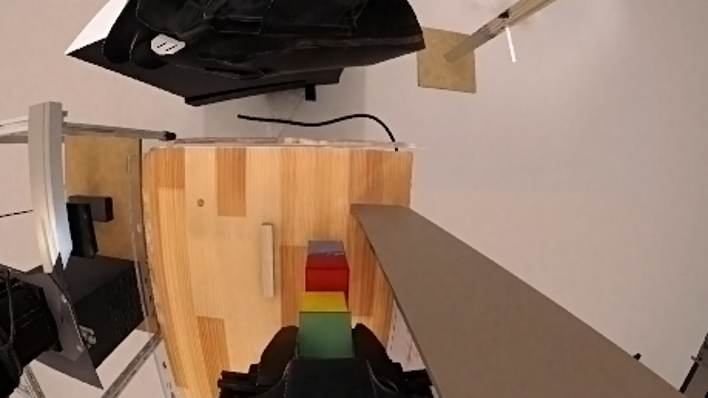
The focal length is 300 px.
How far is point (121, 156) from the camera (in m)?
0.627
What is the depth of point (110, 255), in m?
0.656
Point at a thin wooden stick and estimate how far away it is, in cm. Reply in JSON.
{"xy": [269, 279], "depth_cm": 26.5}
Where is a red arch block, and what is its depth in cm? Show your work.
Pixel: (318, 273)
Edges: (305, 283), (348, 283)
Span in pixels = 348 - 305 = 43 px
Real span ~ 2.9 cm
Distance from the camera = focal length * real span / span in pixels = 300 * 2.9 / 43 = 20.2 cm
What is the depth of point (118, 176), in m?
0.633
